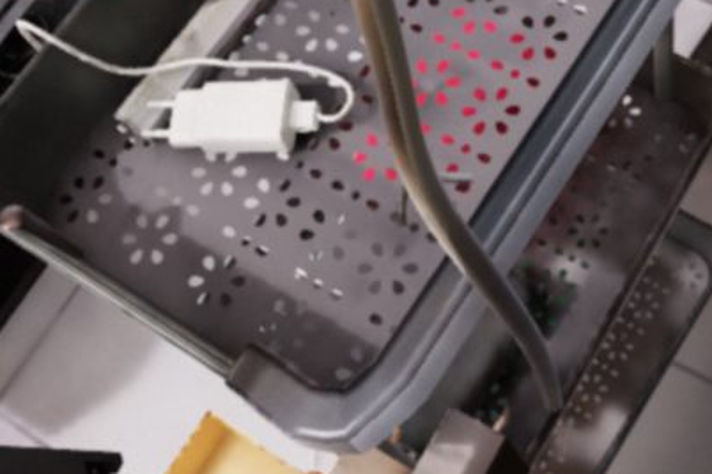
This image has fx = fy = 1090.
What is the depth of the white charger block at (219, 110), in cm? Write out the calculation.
Real size ≈ 3.8 cm
Edges: (219, 81), (221, 151)
Apparent size = sqrt((221 - 219)^2 + (151 - 81)^2) = 70 px
Distance from the camera = focal length * real size / apparent size = 1090 * 3.8 / 70 = 59.2 cm
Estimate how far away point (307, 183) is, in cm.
57.4
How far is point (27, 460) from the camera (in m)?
0.540
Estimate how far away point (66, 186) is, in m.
0.602
